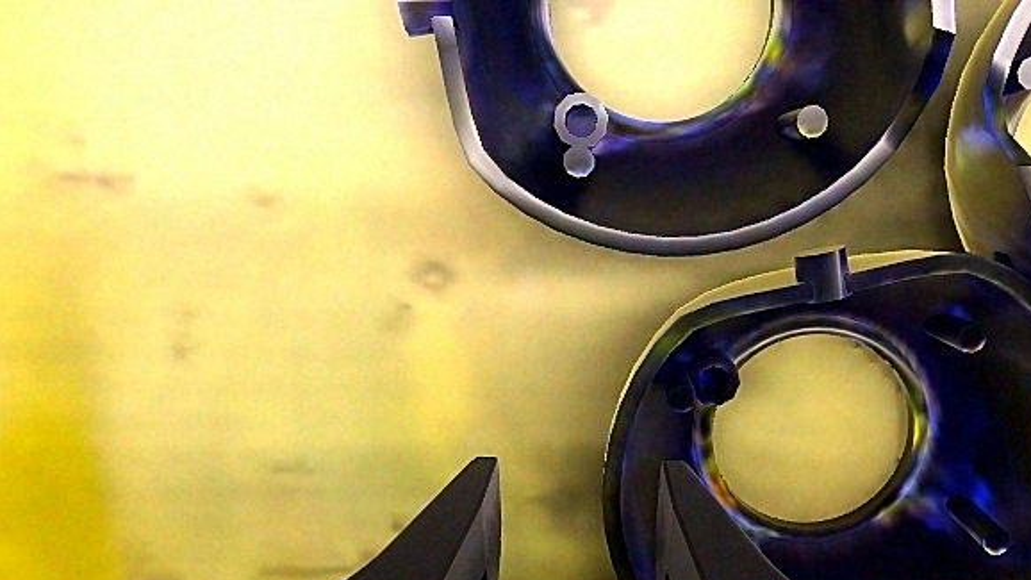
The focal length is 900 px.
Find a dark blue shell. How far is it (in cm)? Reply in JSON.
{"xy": [794, 132], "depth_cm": 11.7}
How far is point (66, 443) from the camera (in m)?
0.145
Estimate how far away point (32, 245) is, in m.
0.138
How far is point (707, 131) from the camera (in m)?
0.133
